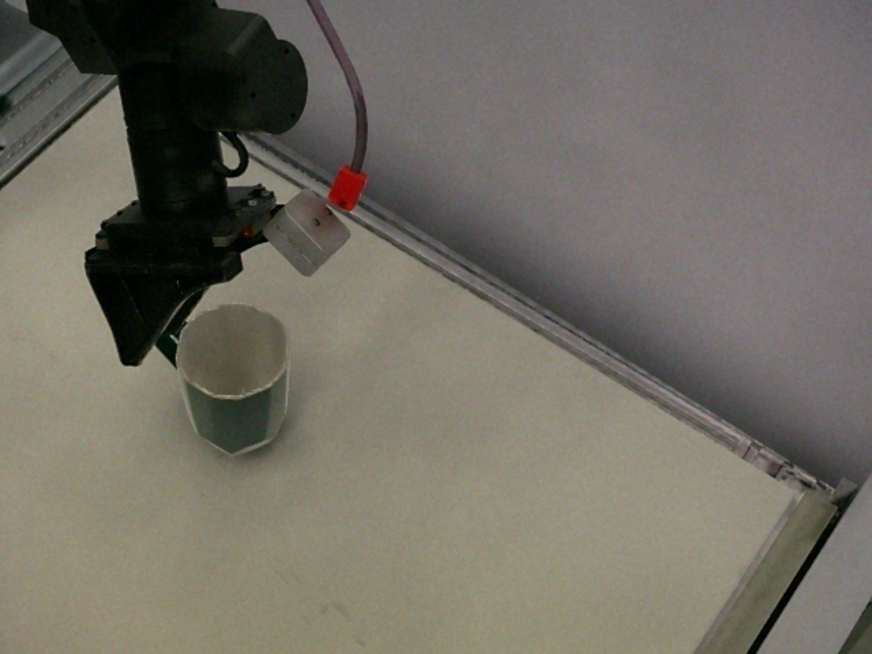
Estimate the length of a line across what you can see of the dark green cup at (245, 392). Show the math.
Physical size ≈ 11.7 cm
Edge pixels: (206, 309), (269, 441)
Size in the image = √((269 − 206)² + (441 − 309)²) = 146 px
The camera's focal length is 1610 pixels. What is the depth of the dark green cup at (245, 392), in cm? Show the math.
Depth = focal length × physical size / size in the image = 1610 × 11.7 / 146 = 129.0 cm
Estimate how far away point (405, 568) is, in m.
1.23
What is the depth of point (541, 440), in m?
1.30
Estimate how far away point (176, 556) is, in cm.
122.3
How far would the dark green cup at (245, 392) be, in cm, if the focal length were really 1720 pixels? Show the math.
Depth = focal length × physical size / size in the image = 1720 × 11.7 / 146 = 137.8 cm
